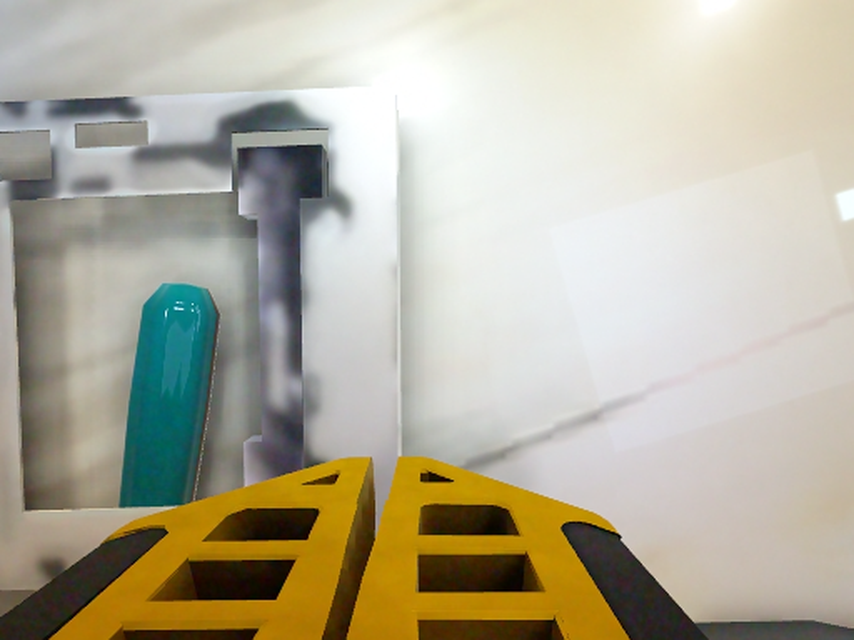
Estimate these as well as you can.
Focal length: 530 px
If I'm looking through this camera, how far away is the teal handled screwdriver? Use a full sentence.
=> The distance between the lens and the teal handled screwdriver is 15.0 cm.
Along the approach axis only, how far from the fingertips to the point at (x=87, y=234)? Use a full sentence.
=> Counting only the direction the gripper points, the point at (x=87, y=234) is ahead of the jaw tips by 9.5 cm.
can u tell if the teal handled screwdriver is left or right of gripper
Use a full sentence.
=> To center on the teal handled screwdriver, the arm must translate left.
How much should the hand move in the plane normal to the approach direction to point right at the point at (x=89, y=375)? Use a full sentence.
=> Aligning the claw with the point at (x=89, y=375) in the gripper frame takes 10.0 cm left and 2.6 cm down.
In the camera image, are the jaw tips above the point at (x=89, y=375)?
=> No.
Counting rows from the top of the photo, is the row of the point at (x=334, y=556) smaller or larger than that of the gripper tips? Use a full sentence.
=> The row number is larger for the point at (x=334, y=556).
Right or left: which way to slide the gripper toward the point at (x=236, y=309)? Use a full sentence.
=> From the hand's current position, the point at (x=236, y=309) is to the left.
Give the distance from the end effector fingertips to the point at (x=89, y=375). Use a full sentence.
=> Measured from the fingertips, the point at (x=89, y=375) is 12.9 cm away.
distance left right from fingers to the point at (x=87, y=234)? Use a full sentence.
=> Measured sideways from the fingers, the position of the point at (x=87, y=234) is 10.0 cm left.
